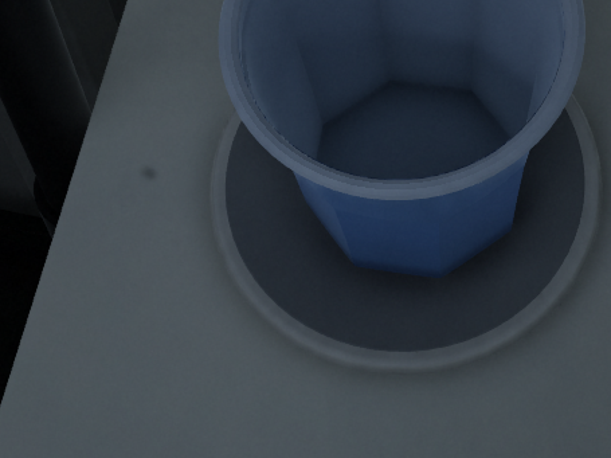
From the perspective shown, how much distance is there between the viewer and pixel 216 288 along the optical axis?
523 millimetres

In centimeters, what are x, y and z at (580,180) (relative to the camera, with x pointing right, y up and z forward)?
(6.1, 1.1, 52.0)

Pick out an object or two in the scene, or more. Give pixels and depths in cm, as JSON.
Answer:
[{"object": "blue cup", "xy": [378, 97], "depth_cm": 53.0}]

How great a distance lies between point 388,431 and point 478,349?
0.027 meters

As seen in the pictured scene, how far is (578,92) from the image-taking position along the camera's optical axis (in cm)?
53.3

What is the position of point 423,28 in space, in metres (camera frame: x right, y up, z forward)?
(0.026, 0.044, 0.507)

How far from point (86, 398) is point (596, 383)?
0.370 ft

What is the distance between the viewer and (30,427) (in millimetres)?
514

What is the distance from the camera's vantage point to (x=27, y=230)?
1266mm

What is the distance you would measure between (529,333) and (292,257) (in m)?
0.055

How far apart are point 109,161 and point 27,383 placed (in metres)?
0.056

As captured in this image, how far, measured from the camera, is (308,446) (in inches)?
19.97

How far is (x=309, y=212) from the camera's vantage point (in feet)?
1.715

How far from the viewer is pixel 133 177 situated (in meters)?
0.534

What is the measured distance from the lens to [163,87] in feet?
1.779
